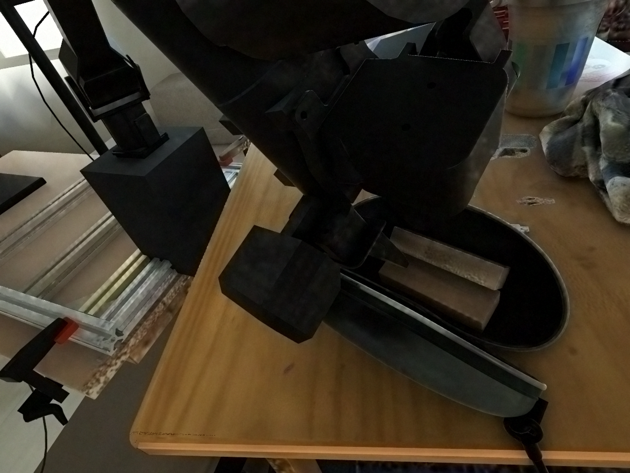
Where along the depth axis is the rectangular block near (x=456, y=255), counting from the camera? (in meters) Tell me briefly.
0.221m, roughly.
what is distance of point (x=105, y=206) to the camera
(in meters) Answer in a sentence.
Its depth is about 0.898m.
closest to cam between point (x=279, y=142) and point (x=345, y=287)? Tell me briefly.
Point (x=279, y=142).
